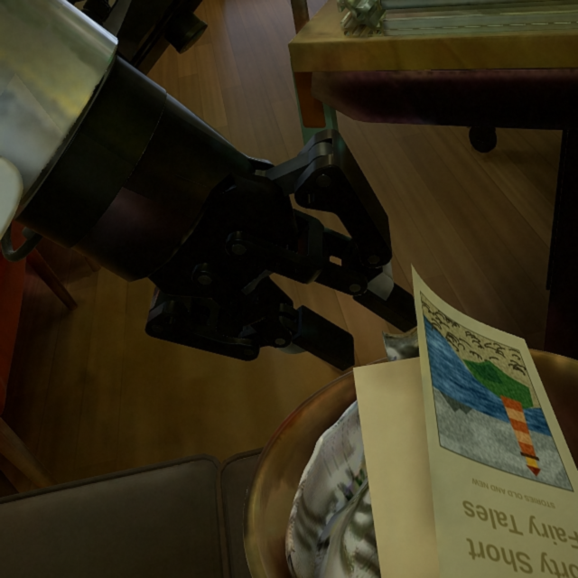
### distance camera the spot at pixel (202, 323)
Looks like 13.1 inches.

### distance camera the spot at pixel (55, 13)
Looks like 8.5 inches.

### distance camera the spot at pixel (313, 198)
Looks like 10.1 inches.

